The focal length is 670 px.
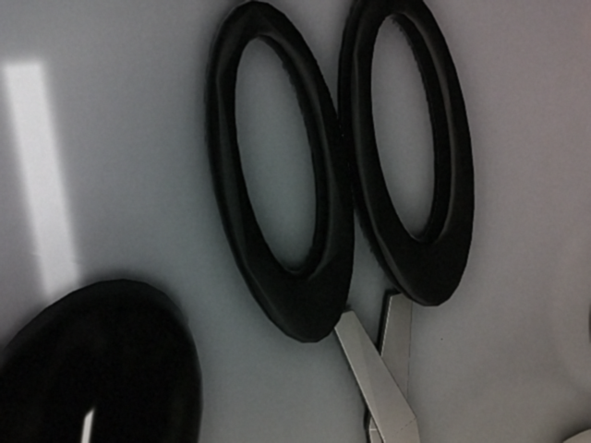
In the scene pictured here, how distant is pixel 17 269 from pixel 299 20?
0.09 m

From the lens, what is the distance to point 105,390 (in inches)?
5.60

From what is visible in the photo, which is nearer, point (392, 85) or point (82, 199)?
point (82, 199)

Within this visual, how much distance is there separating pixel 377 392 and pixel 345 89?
82 millimetres

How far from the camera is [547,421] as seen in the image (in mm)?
211

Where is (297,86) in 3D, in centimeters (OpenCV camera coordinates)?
(0.1, -3.4, 16.6)

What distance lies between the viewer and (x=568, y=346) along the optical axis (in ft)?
0.69

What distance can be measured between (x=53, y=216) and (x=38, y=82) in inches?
1.22

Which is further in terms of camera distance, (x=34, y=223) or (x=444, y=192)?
(x=444, y=192)

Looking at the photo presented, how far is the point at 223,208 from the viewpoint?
162 millimetres

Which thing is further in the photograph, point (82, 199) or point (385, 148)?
point (385, 148)

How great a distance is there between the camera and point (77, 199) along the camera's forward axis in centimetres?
15.8

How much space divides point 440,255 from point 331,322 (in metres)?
0.04

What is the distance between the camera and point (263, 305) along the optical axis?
0.551 ft

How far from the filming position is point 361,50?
0.17 m

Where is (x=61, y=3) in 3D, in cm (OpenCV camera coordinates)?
(-5.3, -5.0, 15.2)

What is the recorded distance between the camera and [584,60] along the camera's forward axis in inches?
7.79
